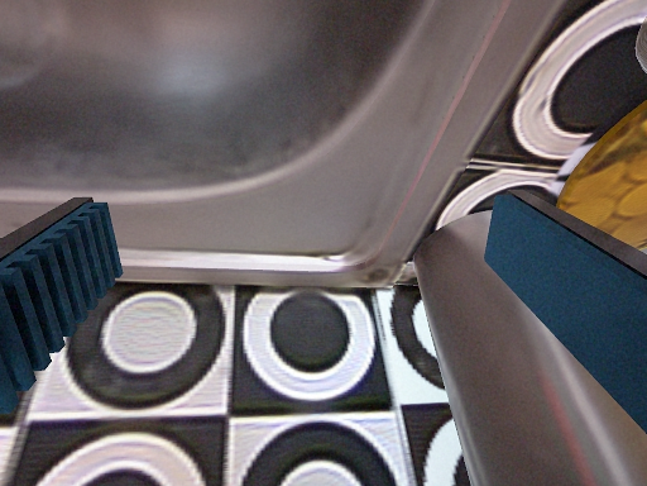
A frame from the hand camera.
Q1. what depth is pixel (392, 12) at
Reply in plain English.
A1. The camera is separated from pixel (392, 12) by 6.1 inches.

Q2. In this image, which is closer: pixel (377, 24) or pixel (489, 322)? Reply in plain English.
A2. Of pixel (377, 24) and pixel (489, 322), nearest the camera position is pixel (377, 24).

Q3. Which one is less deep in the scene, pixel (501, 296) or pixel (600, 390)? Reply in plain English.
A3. Of pixel (600, 390) and pixel (501, 296), the one nearer the lens is pixel (600, 390).

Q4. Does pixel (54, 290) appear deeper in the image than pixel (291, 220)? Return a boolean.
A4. False

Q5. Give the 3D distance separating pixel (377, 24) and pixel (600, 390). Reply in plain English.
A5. Pixel (377, 24) and pixel (600, 390) sit about 7.1 inches from each other.

